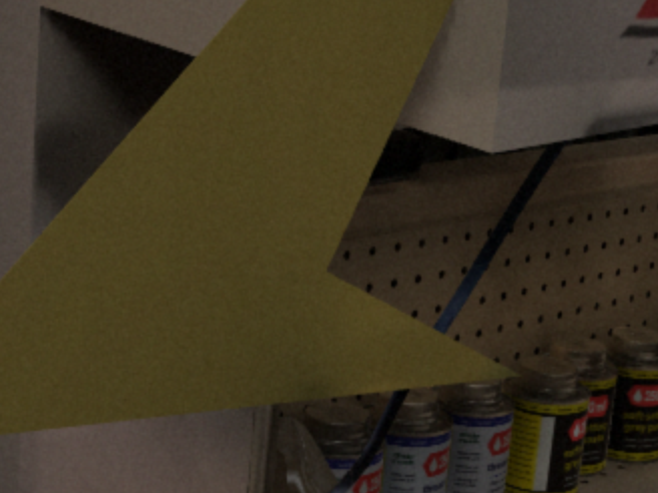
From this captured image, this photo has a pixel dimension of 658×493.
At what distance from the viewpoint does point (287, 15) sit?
54.9 cm

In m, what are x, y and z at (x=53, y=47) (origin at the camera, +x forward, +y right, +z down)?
(0.790, -0.125, -0.091)

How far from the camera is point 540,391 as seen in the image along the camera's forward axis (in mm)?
1228

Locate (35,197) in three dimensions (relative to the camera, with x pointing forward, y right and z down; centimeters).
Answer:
(80.2, -13.5, -2.3)

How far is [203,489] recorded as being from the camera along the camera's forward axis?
3.092 feet

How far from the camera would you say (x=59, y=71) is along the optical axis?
2.611 feet

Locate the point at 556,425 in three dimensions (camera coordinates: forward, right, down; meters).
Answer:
(1.224, 0.164, 0.129)

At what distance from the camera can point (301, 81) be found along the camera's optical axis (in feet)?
1.837

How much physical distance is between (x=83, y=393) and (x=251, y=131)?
99 mm

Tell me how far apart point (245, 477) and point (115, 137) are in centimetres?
23.5

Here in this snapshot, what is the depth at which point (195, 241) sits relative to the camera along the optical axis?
0.539 m

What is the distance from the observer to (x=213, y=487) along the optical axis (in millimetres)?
949

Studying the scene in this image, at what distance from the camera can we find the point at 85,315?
512 mm

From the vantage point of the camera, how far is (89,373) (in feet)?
1.699

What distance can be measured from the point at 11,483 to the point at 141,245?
1.150 ft
